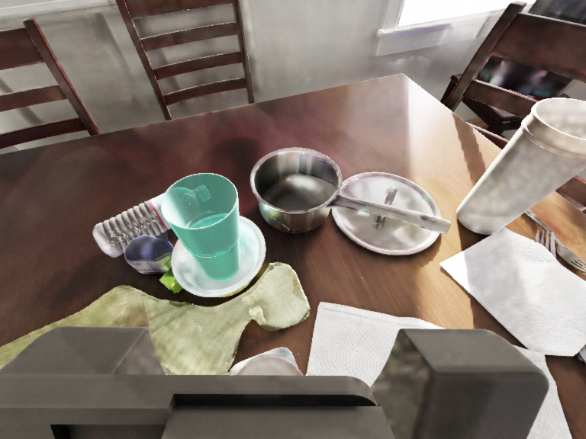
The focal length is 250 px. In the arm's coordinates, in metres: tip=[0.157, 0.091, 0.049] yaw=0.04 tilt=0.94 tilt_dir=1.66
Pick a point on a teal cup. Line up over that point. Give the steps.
Teal cup: at (190, 212)
Where the gripper would land: (273, 388)
Error right in the image ≈ -0.115 m
Error up in the image ≈ 0.200 m
Image right, in the arm's axes = (cos(yaw), sin(yaw)) = (cos(0.04), sin(0.04)) = (0.999, 0.040)
Image up, in the arm's axes = (-sin(yaw), cos(yaw)) = (-0.040, 0.999)
Move = error right · image right + error up · image up = -0.115 · (0.999, 0.040) + 0.200 · (-0.040, 0.999) = (-0.123, 0.195) m
Target = tip + move = (0.157, 0.091) + (-0.123, 0.195) = (0.034, 0.286) m
Length of the move = √((-0.123)² + 0.195²) = 0.231 m
Already lined up (within 0.02 m)? 0.231 ≥ 0.02, so no
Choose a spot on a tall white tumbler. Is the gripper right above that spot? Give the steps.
Tall white tumbler: at (548, 155)
Where the gripper would land: (273, 388)
Error right in the image ≈ 0.330 m
Error up in the image ≈ 0.233 m
Image right, in the arm's axes = (cos(yaw), sin(yaw)) = (cos(0.04), sin(0.04)) = (0.999, 0.040)
Image up, in the arm's axes = (-sin(yaw), cos(yaw)) = (-0.040, 0.999)
Move = error right · image right + error up · image up = 0.330 · (0.999, 0.040) + 0.233 · (-0.040, 0.999) = (0.320, 0.246) m
Target = tip + move = (0.157, 0.091) + (0.320, 0.246) = (0.477, 0.337) m
Length of the move = √(0.320² + 0.246²) = 0.404 m
Lined up (within 0.02 m)? 0.404 ≥ 0.02, so no
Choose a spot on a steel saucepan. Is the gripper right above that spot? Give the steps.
Steel saucepan: at (282, 192)
Where the gripper would land: (273, 388)
Error right in the image ≈ 0.012 m
Error up in the image ≈ 0.335 m
Image right, in the arm's axes = (cos(yaw), sin(yaw)) = (cos(0.04), sin(0.04)) = (0.999, 0.040)
Image up, in the arm's axes = (-sin(yaw), cos(yaw)) = (-0.040, 0.999)
Move = error right · image right + error up · image up = 0.012 · (0.999, 0.040) + 0.335 · (-0.040, 0.999) = (-0.001, 0.335) m
Target = tip + move = (0.157, 0.091) + (-0.001, 0.335) = (0.156, 0.426) m
Length of the move = √((-0.001)² + 0.335²) = 0.335 m
Lined up (within 0.02 m)? 0.335 ≥ 0.02, so no
